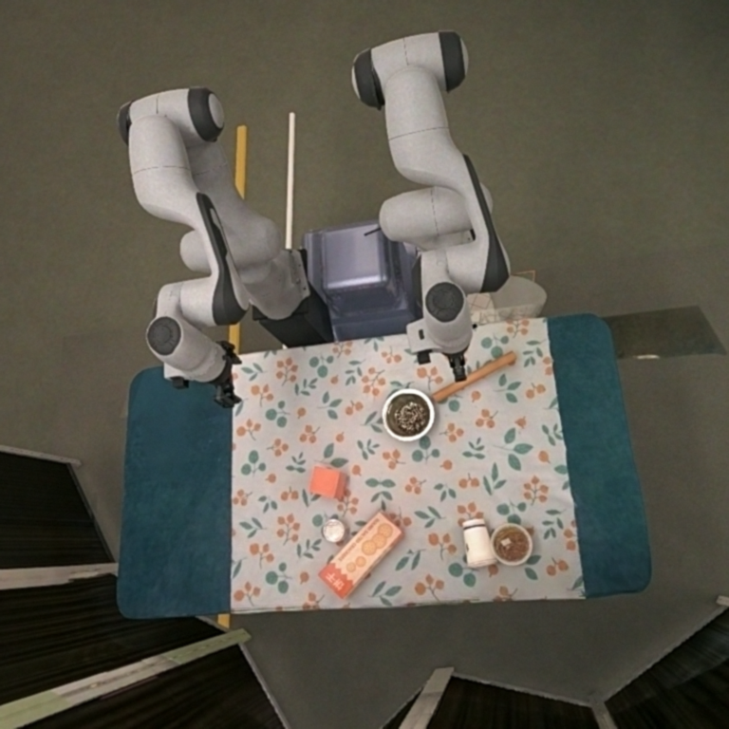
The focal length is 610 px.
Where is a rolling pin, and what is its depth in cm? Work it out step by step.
Position in the image: (478, 373)
Opposite edges: (433, 398), (515, 354)
Size in the image = sqrt((515 - 433)^2 + (398 - 354)^2) = 93 px
Real size ≈ 24.0 cm
Depth = focal length * real size / size in the image = 610 * 24.0 / 93 = 157.4 cm
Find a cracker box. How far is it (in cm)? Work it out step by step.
Position in the image: (360, 552)
Opposite edges: (330, 587), (393, 522)
Size in the image = sqrt((393 - 330)^2 + (587 - 522)^2) = 91 px
Real size ≈ 22.3 cm
Depth = focal length * real size / size in the image = 610 * 22.3 / 91 = 149.5 cm
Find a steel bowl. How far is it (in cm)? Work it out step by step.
Position in the image: (403, 396)
Opposite edges: (382, 414), (433, 414)
Size in the image = 433 - 382 = 51 px
Real size ≈ 13.4 cm
Depth = focal length * real size / size in the image = 610 * 13.4 / 51 = 160.3 cm
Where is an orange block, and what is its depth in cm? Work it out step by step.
Position in the image: (328, 478)
Opposite edges: (311, 478), (344, 486)
Size in the image = sqrt((344 - 311)^2 + (486 - 478)^2) = 34 px
Real size ≈ 9.3 cm
Depth = focal length * real size / size in the image = 610 * 9.3 / 34 = 166.9 cm
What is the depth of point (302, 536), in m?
1.61
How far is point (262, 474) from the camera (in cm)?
168.3
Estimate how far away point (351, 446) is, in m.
1.65
